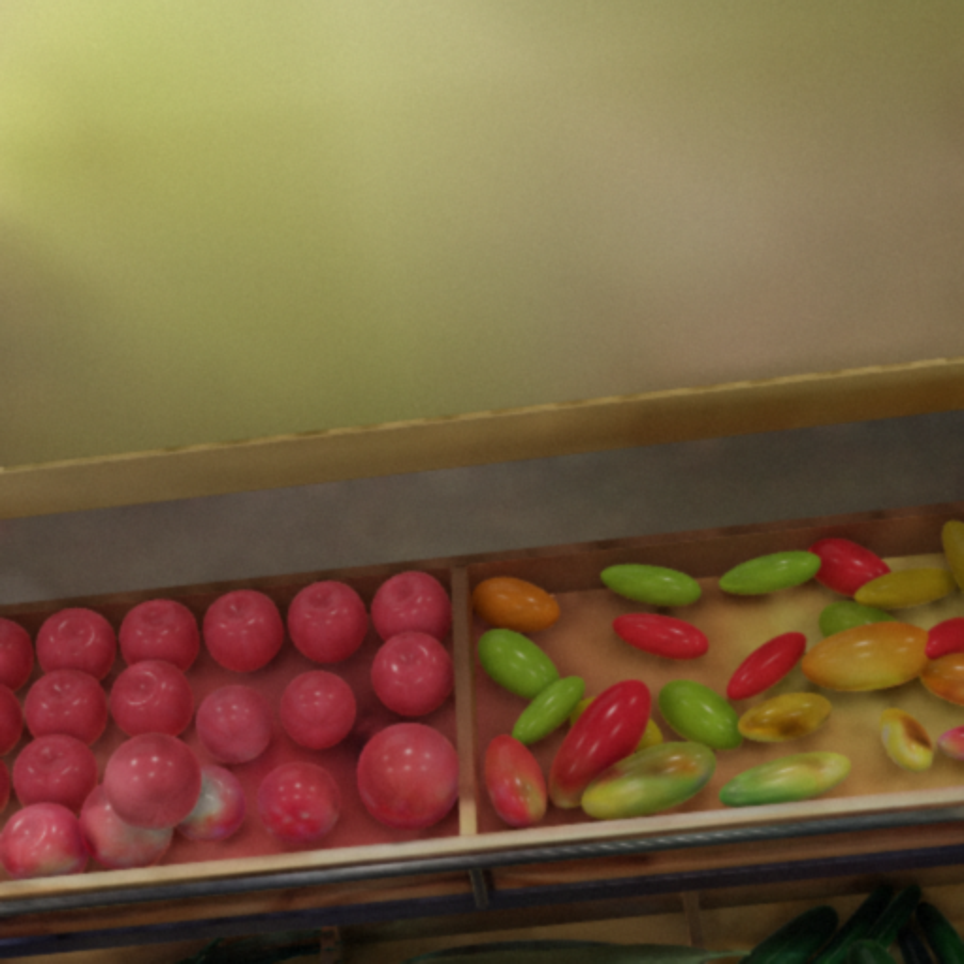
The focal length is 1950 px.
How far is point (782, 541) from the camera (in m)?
1.880
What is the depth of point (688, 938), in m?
2.109
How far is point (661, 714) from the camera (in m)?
1.765
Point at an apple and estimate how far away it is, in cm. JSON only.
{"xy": [243, 644], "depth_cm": 184.0}
